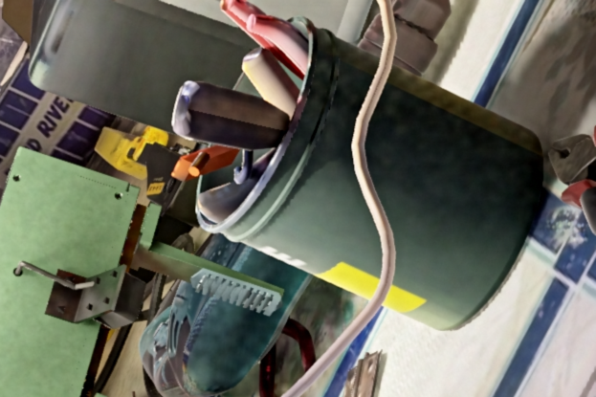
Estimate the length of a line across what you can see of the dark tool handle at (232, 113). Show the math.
Actual size: about 2.7 cm
Endpoints: (224, 146), (238, 90)
Size in pixels = sqrt((238 - 224)^2 + (146 - 90)^2) = 58 px
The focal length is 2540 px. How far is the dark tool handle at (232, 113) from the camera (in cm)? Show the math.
Depth = focal length * actual size / size in pixels = 2540 * 2.7 / 58 = 118.2 cm
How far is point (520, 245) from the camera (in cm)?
129.4
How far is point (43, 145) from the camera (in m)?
2.159
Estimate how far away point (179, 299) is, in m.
1.520
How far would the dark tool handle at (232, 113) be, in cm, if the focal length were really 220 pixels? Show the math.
Depth = focal length * actual size / size in pixels = 220 * 2.7 / 58 = 10.2 cm
